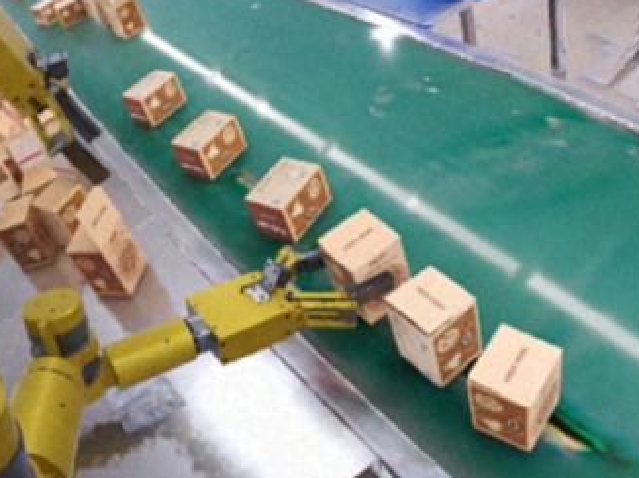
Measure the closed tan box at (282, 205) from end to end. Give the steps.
Real span: about 14.1 cm
Endpoints: (258, 232), (321, 164)
Span in the image = sqrt((321 - 258)^2 + (232 - 164)^2) = 93 px
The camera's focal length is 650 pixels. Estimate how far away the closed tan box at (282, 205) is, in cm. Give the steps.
Depth = focal length * real span / span in the image = 650 * 14.1 / 93 = 98.5 cm
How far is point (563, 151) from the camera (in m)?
1.000
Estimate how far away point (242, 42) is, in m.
1.507
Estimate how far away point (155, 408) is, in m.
0.779
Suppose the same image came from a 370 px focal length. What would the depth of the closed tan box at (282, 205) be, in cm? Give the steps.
Depth = focal length * real span / span in the image = 370 * 14.1 / 93 = 56.1 cm
